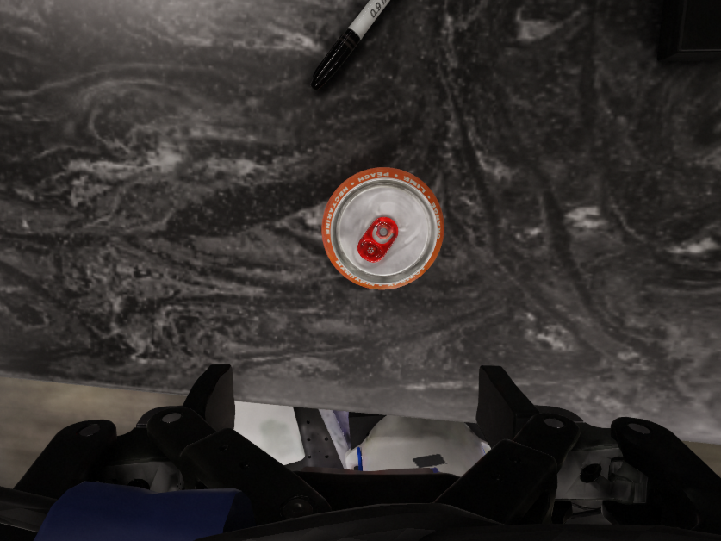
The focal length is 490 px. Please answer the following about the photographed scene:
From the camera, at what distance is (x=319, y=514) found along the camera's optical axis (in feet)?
0.173

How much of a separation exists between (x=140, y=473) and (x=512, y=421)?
10.0 cm

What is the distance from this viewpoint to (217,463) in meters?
0.097

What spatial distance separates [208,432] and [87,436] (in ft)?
0.095

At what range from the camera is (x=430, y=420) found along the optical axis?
0.571 metres

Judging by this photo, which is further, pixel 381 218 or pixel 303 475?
pixel 381 218

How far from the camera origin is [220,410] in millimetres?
150

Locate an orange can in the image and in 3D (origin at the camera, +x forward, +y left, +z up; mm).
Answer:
(359, 224), at (254, 1, 24)

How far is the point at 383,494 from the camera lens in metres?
0.100

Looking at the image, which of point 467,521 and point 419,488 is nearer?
point 467,521

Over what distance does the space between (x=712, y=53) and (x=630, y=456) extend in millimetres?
368

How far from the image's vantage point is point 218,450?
0.334ft

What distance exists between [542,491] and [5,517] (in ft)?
0.308

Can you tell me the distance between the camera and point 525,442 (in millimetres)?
118

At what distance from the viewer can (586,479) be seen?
12.8cm

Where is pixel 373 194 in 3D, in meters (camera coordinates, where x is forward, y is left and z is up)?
(0.252, -0.006, 0.039)

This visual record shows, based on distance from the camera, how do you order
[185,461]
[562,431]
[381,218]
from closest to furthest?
[185,461] < [562,431] < [381,218]

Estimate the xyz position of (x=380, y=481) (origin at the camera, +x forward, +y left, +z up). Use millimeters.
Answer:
(104, -4, -45)
